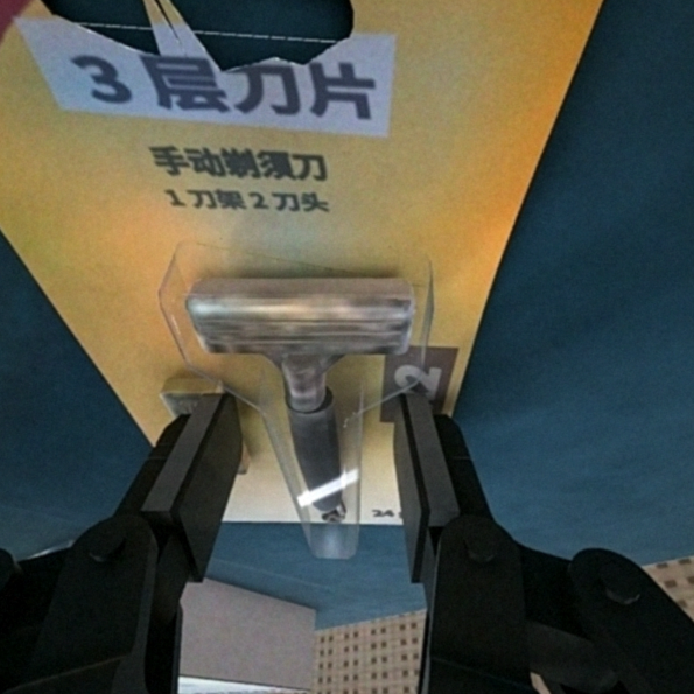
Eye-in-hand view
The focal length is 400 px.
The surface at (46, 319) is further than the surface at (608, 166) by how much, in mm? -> About 27 millimetres further away.
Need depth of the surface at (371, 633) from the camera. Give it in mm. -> 656 millimetres or so.
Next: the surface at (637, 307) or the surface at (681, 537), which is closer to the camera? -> The surface at (637, 307), it seems.
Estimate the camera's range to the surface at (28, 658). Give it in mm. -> About 60 millimetres.
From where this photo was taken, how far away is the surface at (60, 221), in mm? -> 73 millimetres from the camera.
